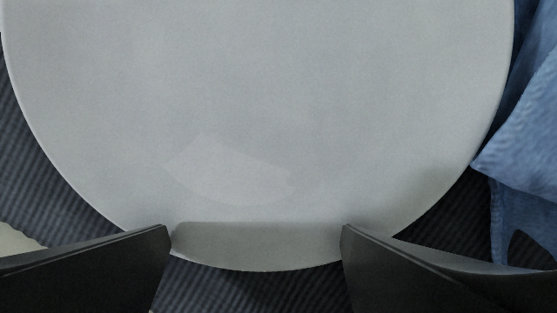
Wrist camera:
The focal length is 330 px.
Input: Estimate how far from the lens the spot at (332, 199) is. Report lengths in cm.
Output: 11.8 cm
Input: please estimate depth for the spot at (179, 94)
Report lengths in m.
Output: 0.099 m
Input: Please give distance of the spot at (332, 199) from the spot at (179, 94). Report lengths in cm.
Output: 6.3 cm
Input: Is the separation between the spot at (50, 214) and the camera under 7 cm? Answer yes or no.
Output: no
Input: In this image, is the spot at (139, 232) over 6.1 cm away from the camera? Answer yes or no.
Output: yes
